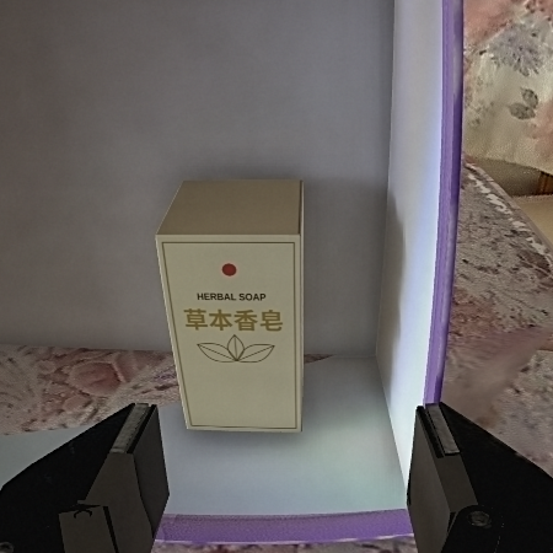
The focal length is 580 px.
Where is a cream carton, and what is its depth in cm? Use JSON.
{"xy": [223, 279], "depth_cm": 20.5}
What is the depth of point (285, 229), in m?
0.200
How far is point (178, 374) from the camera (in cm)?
22.8
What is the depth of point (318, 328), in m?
0.292
